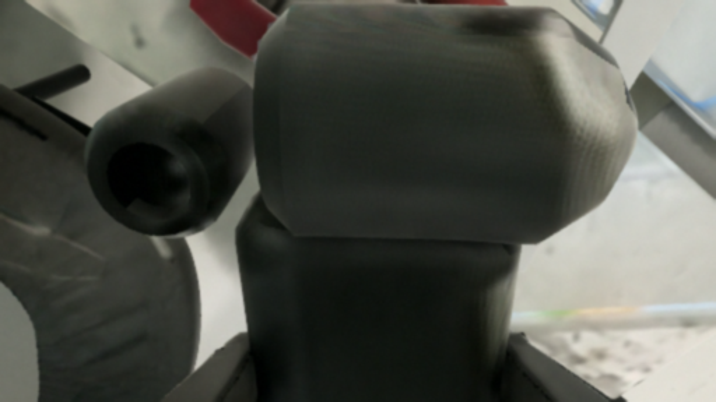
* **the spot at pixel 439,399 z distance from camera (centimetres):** 7.9
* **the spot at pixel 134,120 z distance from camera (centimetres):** 6.3
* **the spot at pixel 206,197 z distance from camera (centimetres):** 6.7
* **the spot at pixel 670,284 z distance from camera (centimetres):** 15.6
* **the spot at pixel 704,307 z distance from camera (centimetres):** 16.0
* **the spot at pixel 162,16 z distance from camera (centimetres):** 12.4
